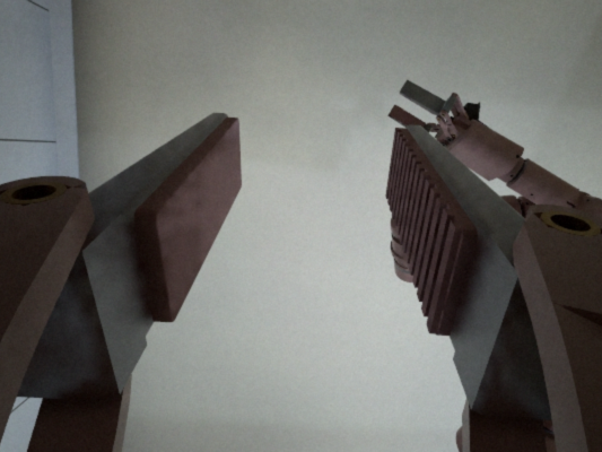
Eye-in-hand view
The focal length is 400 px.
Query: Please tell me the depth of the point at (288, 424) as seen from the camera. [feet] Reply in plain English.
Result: That's 5 feet.
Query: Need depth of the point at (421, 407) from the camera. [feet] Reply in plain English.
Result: That's 5 feet.
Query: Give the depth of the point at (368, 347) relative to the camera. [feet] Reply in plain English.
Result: It's roughly 5 feet from the lens.
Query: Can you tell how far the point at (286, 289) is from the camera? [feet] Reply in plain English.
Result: Maybe 5 feet.
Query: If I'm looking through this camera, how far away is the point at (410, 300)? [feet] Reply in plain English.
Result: That's 5 feet.
